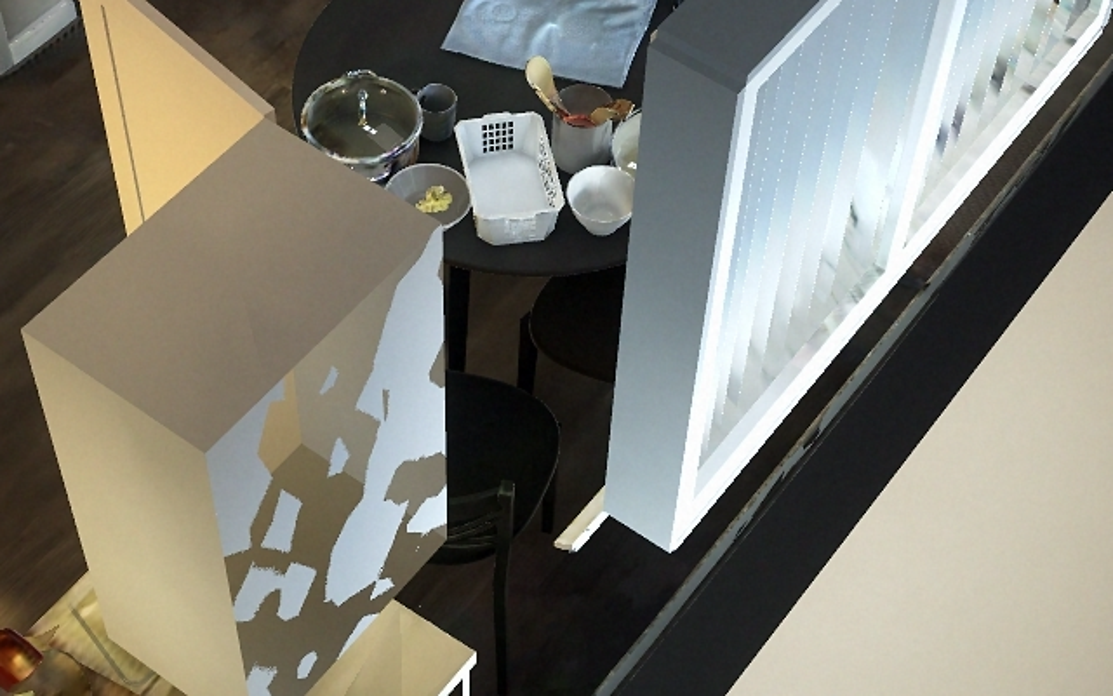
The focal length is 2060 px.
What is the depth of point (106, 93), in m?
3.05
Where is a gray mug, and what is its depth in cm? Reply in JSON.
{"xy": [440, 107], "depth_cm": 452.8}
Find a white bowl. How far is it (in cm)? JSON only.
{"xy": [599, 187], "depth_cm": 439.0}
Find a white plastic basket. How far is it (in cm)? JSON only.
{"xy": [503, 204], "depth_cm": 440.5}
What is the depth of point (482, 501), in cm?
383.8
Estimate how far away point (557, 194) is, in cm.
430.4
